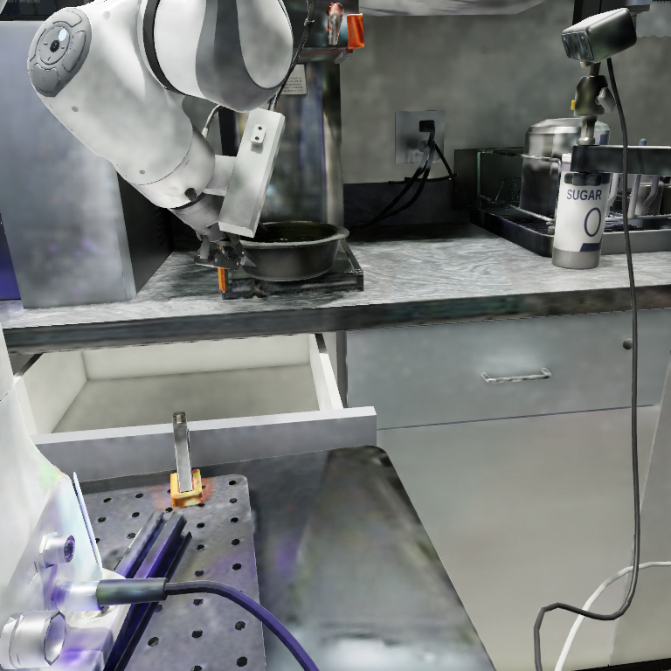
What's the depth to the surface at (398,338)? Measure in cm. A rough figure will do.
83 centimeters
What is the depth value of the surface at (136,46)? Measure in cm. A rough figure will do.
48 centimeters
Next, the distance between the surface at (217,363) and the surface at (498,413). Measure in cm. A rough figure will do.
51 centimeters
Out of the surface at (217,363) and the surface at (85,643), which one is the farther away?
the surface at (217,363)
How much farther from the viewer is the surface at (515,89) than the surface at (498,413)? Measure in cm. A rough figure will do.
42 centimeters
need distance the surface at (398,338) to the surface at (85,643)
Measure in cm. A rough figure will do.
60 centimeters
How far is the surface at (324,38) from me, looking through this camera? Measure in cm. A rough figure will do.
72 centimeters
